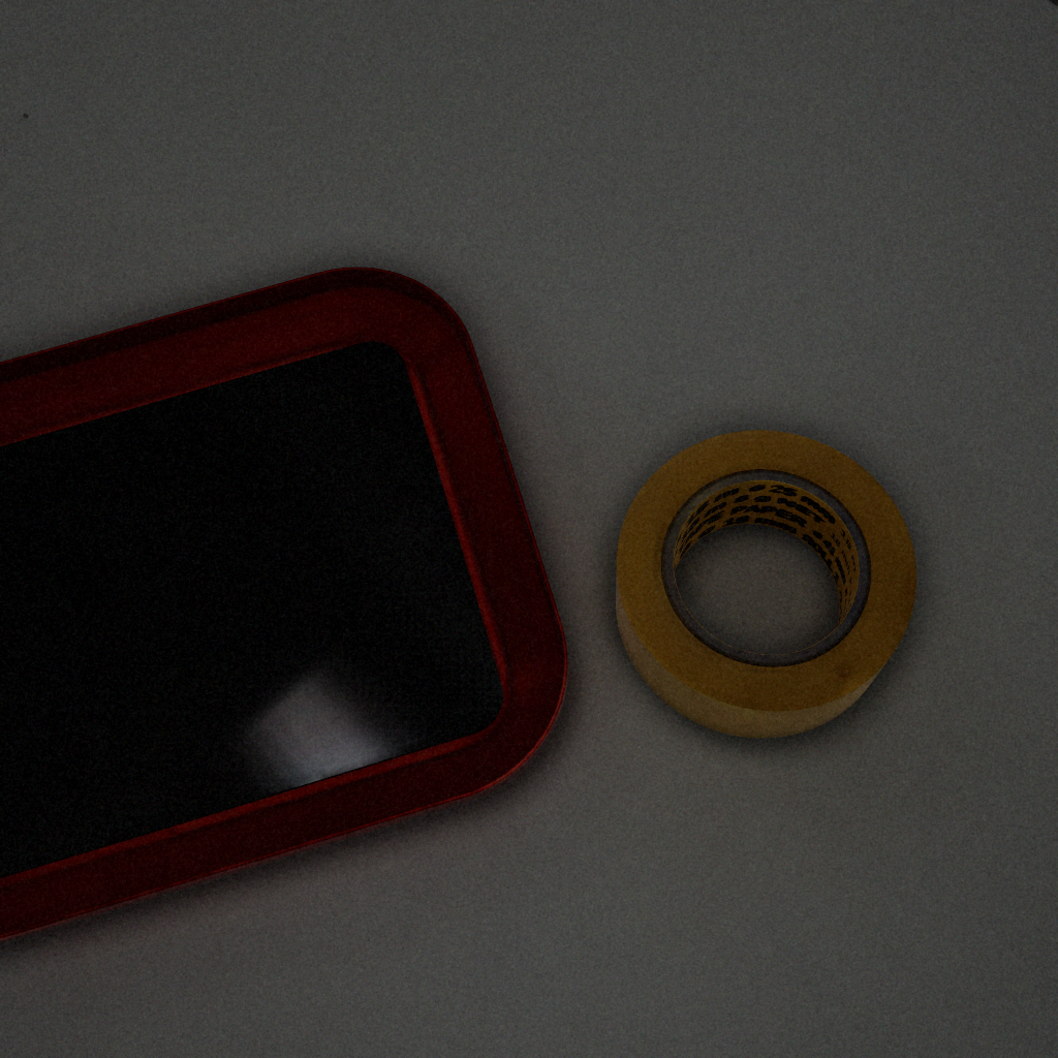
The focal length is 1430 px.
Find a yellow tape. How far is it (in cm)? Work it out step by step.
Location: (805, 684)
Endpoints: (766, 429), (766, 737)
Size in pixels = 737 - 429 = 308 px
Real size ~ 4.4 cm
Depth = focal length * real size / size in pixels = 1430 * 4.4 / 308 = 20.4 cm
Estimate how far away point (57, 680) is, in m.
0.216
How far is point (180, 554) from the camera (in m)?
0.222
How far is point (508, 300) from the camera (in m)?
0.238
